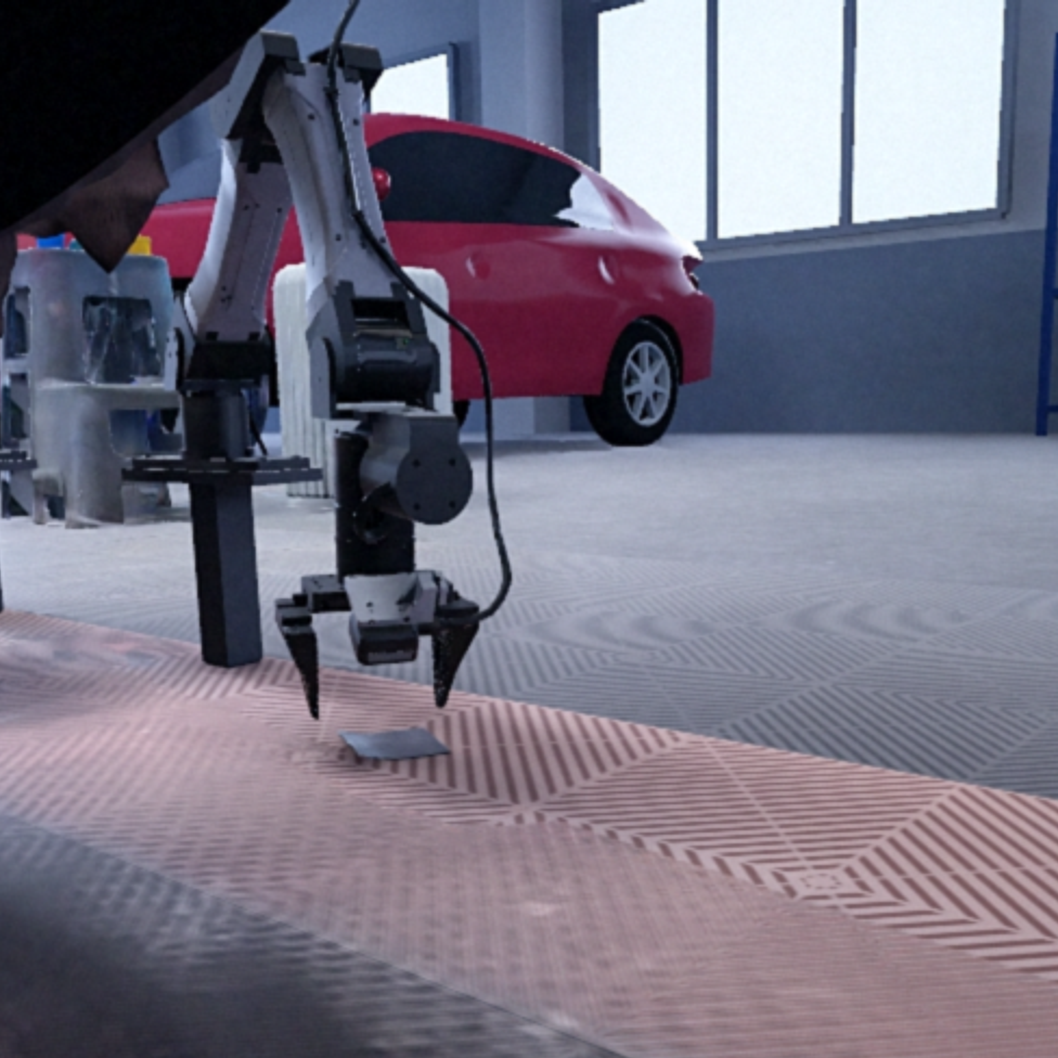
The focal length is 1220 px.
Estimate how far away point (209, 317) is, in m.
1.072
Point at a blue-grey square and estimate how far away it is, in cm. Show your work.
Pixel: (400, 751)
Edges: (351, 746), (441, 742)
Span in the image = √((441 − 351)² + (746 − 742)²) = 90 px
Real span ≈ 6.8 cm
Depth = focal length × real span ÷ span in the image = 1220 × 6.8 ÷ 90 = 92.2 cm
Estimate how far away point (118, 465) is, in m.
2.619
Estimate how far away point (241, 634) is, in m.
1.192
